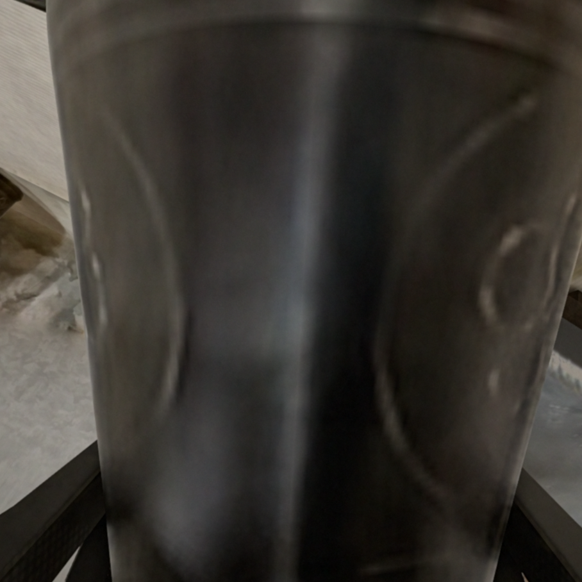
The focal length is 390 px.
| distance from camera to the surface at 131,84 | 0.04 metres |
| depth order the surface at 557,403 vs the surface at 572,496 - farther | The surface at 572,496 |
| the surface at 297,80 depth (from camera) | 0.03 metres |
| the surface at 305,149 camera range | 0.04 metres |
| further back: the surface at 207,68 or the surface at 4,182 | The surface at 4,182 |
